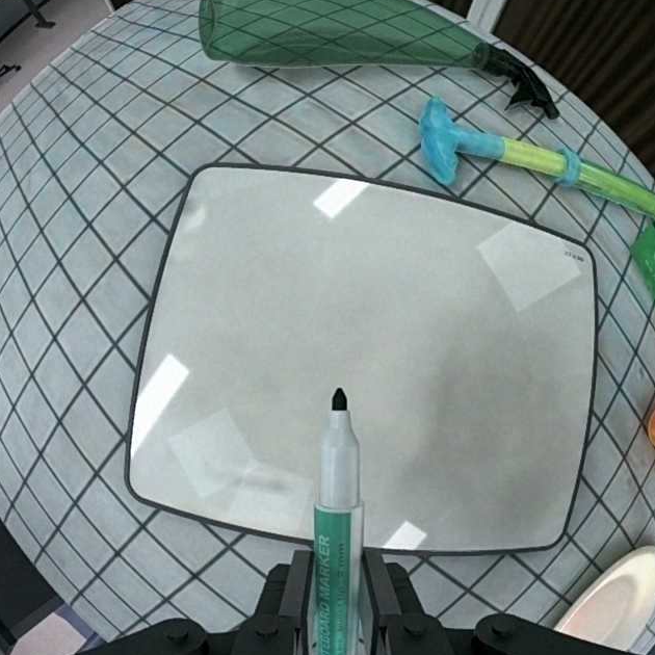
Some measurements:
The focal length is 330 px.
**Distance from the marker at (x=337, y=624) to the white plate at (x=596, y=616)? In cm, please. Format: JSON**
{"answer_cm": 29.9}

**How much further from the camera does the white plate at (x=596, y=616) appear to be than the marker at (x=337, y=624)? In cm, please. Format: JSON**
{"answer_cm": 6.8}

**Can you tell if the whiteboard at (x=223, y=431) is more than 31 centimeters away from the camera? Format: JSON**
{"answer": false}

